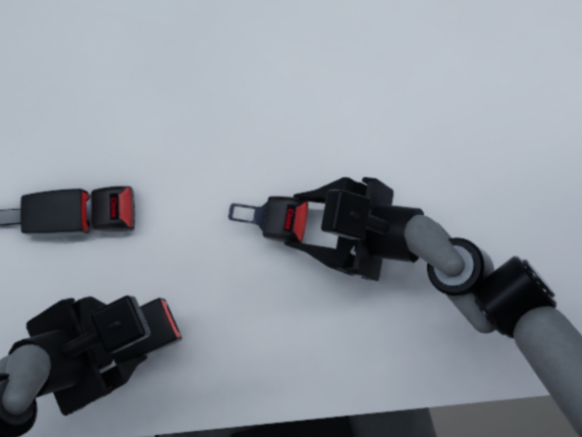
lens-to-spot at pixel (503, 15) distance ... 108.6 cm
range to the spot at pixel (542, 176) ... 105.6 cm
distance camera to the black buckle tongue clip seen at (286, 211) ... 100.7 cm
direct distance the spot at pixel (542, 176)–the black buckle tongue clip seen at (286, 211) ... 30.0 cm
